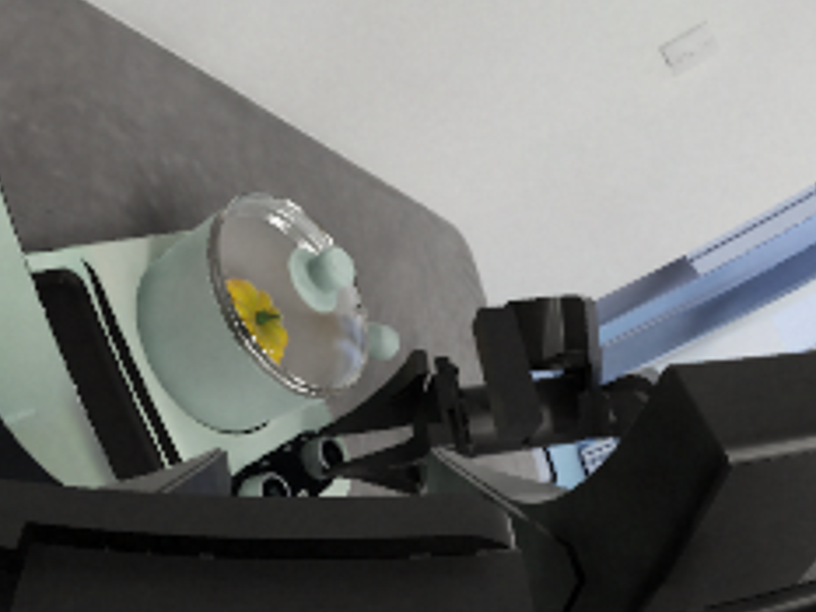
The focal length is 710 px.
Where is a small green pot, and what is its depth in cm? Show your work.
Position in the image: (204, 389)
Endpoints: (162, 255), (274, 419)
Size in pixels = √((274 − 162)² + (419 − 255)²) = 199 px
Actual size ≈ 14.1 cm
Distance from the camera = focal length × actual size ÷ size in pixels = 710 × 14.1 ÷ 199 = 50.3 cm
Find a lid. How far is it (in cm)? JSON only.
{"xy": [257, 232], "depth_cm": 48.0}
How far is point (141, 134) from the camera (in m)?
0.675
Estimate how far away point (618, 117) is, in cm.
108.9
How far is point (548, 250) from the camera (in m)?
1.438
